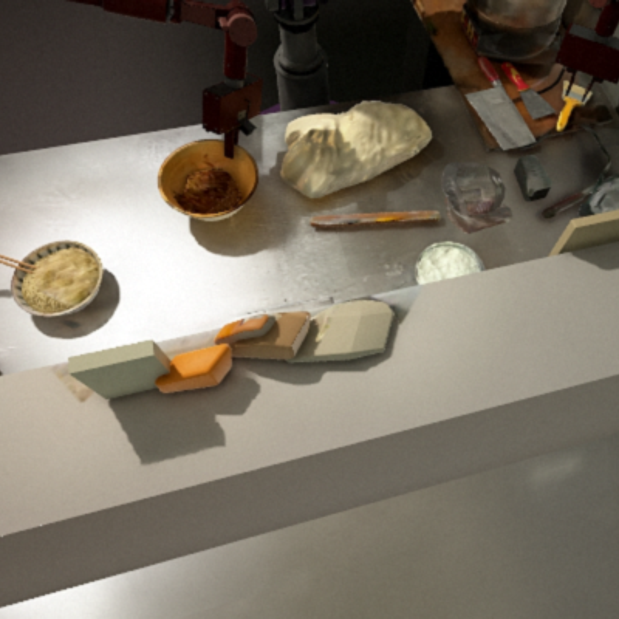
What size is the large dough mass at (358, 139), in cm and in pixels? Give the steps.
True size ≈ 36.4 cm
Opposite edges: (281, 167), (421, 117)
Size in pixels = √((421 - 281)² + (167 - 117)²) = 149 px
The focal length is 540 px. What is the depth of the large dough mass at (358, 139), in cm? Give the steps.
Distance from the camera = focal length · true size / size in pixels = 540 · 36.4 / 149 = 131.9 cm
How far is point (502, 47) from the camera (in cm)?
151.9
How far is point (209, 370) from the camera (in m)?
0.811
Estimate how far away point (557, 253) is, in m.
1.026
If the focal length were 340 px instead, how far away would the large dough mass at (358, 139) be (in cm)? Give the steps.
Distance from the camera = focal length · true size / size in pixels = 340 · 36.4 / 149 = 83.1 cm
